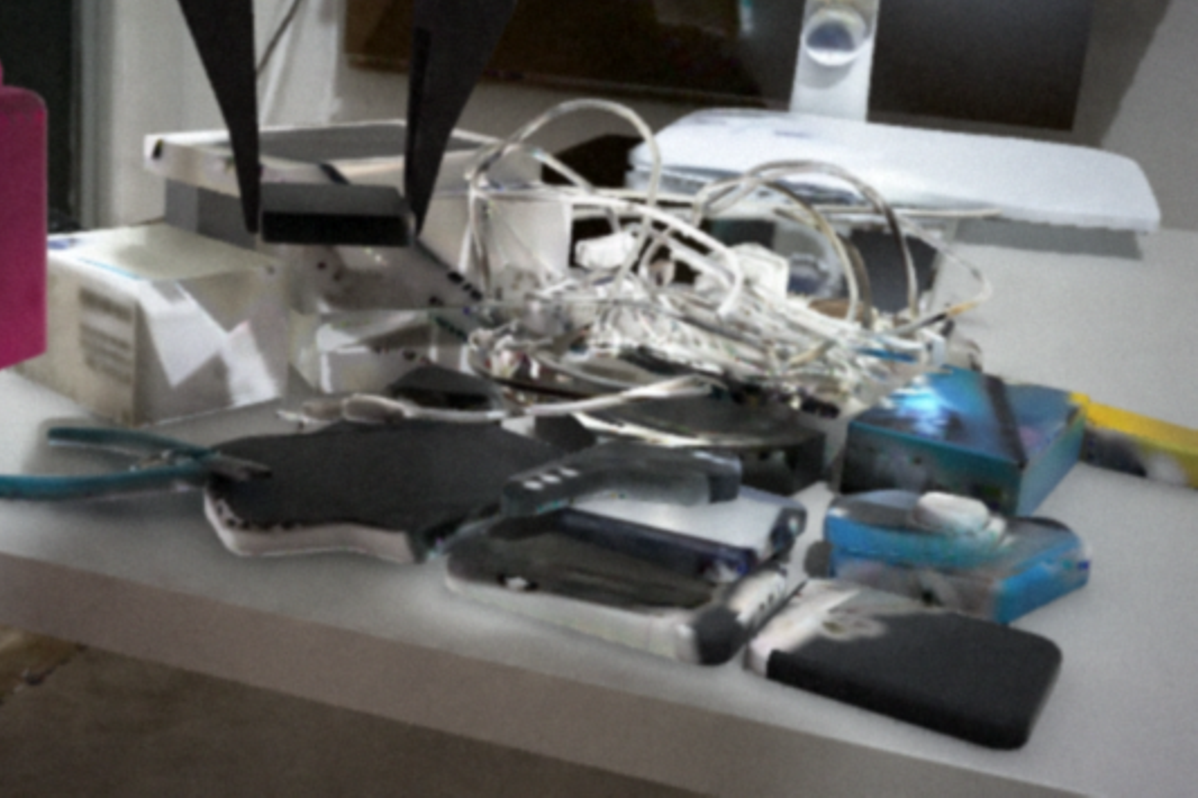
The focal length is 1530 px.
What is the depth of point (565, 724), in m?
0.413
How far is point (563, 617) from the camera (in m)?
0.436
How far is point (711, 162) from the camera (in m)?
1.108
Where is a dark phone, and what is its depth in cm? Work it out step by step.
Location: (859, 666)
Edge pixels: (766, 617), (1047, 701)
Span in pixels = √((1047 − 766)² + (701 − 617)²) = 293 px
Actual span ≈ 7.6 cm
Depth = focal length × actual span ÷ span in pixels = 1530 × 7.6 ÷ 293 = 39.7 cm
